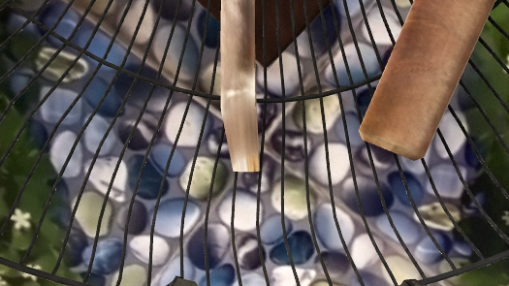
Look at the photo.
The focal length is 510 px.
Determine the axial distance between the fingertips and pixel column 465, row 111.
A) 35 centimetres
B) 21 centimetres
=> A) 35 centimetres
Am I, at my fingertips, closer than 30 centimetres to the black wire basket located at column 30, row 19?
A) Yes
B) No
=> A) Yes
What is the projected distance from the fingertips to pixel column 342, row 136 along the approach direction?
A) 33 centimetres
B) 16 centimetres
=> A) 33 centimetres
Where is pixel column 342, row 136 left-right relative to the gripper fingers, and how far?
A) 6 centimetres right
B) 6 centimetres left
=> A) 6 centimetres right
